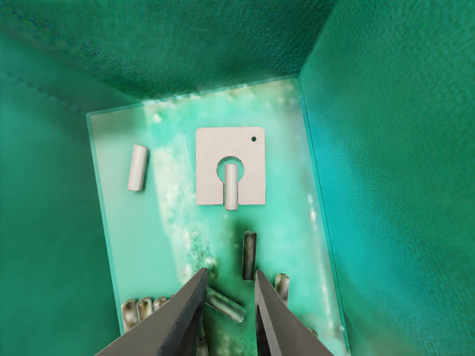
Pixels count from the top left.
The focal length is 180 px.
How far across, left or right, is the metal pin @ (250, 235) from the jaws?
11 millimetres to the right.

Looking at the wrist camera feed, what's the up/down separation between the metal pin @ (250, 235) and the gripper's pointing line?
5 millimetres up.

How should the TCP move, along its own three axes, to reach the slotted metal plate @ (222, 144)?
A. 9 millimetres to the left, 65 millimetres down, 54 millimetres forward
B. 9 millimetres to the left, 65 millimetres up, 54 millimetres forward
B

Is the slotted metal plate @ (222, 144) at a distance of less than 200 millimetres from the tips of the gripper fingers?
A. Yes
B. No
A

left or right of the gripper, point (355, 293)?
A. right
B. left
A

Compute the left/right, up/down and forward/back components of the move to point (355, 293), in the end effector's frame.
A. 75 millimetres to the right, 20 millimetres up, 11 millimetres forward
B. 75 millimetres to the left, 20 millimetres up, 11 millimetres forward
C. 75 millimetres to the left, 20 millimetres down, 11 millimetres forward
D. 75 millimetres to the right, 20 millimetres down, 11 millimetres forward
D

